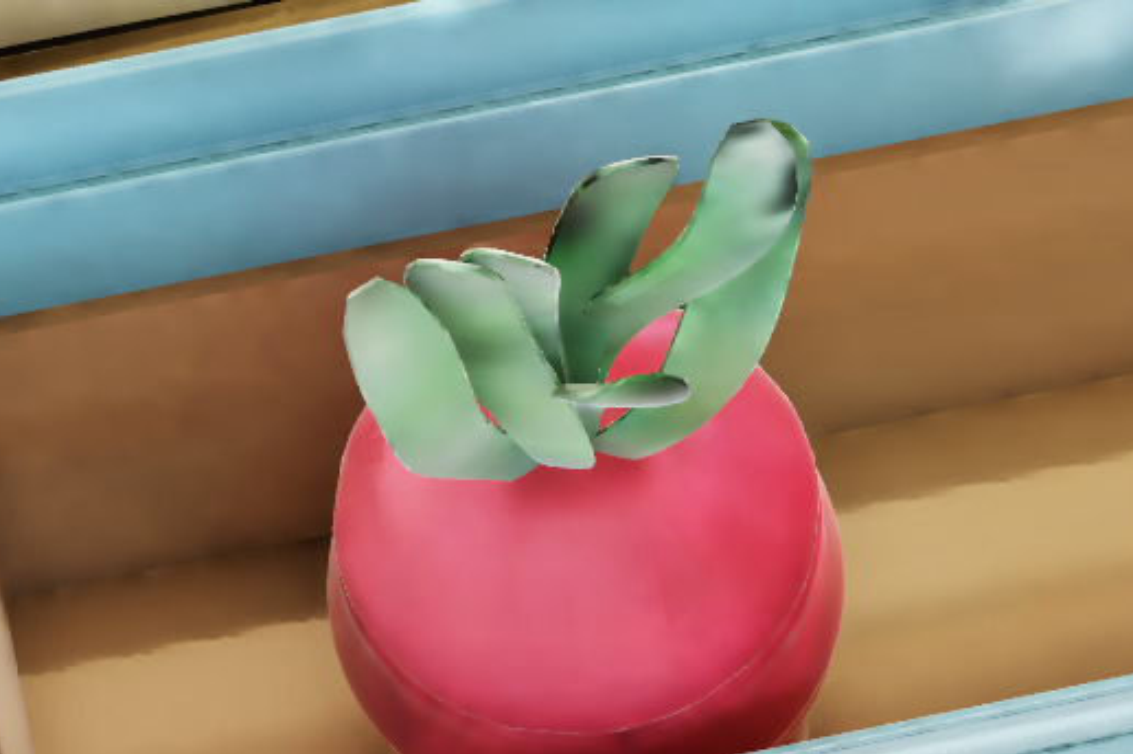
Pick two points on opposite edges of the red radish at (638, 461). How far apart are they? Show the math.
Physical span ~ 4.6 cm
Edges: (337, 486), (810, 447)
Apparent span = sqrt((810 - 337)**2 + (486 - 447)**2) = 475 px
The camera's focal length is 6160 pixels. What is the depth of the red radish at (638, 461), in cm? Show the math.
Depth = focal length * physical span / apparent span = 6160 * 4.6 / 475 = 59.7 cm
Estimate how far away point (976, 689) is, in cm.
64.5
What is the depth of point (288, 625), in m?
0.652
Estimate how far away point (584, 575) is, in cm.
58.4
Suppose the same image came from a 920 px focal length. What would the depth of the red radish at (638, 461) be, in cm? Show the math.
Depth = focal length * physical span / apparent span = 920 * 4.6 / 475 = 8.9 cm
